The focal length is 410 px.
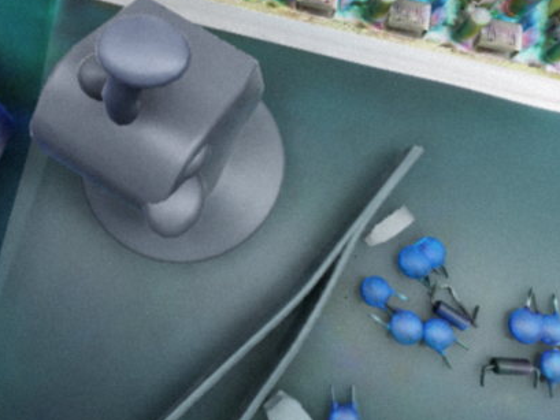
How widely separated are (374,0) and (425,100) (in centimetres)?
3.7

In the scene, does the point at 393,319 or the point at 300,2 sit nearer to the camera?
the point at 393,319

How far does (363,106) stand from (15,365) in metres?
0.12

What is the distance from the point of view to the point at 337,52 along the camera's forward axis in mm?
133

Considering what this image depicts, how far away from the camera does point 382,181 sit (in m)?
0.11

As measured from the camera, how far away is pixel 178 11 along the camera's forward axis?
127 millimetres

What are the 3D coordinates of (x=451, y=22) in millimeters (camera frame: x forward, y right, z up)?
(144, 58, 65)

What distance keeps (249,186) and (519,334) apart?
0.253ft

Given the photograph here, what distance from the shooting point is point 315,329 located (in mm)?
110

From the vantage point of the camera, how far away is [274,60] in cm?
11.9

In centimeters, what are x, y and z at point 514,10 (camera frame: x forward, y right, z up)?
(14.4, 7.8, 6.8)

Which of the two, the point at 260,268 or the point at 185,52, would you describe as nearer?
the point at 185,52

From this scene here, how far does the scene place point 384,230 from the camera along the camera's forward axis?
0.377ft

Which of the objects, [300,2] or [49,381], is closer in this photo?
[49,381]

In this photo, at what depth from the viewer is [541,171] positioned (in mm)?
126

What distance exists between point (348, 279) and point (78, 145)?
77 mm

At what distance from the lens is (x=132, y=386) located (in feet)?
0.33

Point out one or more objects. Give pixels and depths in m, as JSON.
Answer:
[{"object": "dark grey round-based mount", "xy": [171, 163], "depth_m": 0.062}, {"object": "thin grey tweezers", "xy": [327, 260], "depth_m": 0.102}, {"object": "light grey faceted block", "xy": [282, 417], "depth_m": 0.104}, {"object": "dark blue diode", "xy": [445, 308], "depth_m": 0.112}]
